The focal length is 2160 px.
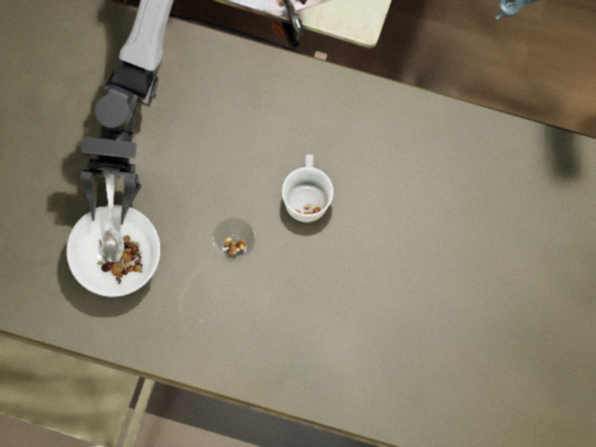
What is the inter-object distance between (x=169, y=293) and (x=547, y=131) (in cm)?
74.1

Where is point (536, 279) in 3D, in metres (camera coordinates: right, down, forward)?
(0.423, 0.100, 3.826)

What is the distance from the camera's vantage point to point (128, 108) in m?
3.645

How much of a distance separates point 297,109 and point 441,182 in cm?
29.2

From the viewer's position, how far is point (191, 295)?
380.4 cm

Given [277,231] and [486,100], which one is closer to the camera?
[277,231]

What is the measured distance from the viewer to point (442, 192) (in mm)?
3860

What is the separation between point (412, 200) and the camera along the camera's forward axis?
385.5 cm

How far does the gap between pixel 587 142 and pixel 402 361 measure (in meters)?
0.526

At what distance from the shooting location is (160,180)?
3.853 metres

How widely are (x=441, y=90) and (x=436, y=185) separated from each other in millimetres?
1023

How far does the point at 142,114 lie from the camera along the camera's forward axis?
152.82 inches

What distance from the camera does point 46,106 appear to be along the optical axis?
388.0cm

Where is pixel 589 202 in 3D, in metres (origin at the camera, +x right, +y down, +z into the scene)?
(0.522, -0.038, 3.862)

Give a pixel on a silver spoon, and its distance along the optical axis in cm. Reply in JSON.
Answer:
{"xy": [114, 250], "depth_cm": 378.2}

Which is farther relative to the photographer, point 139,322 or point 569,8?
point 569,8

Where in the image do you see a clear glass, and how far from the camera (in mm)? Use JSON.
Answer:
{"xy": [236, 225], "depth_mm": 3778}

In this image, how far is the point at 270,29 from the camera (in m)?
4.883

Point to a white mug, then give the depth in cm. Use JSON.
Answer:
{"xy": [319, 195], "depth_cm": 384.6}
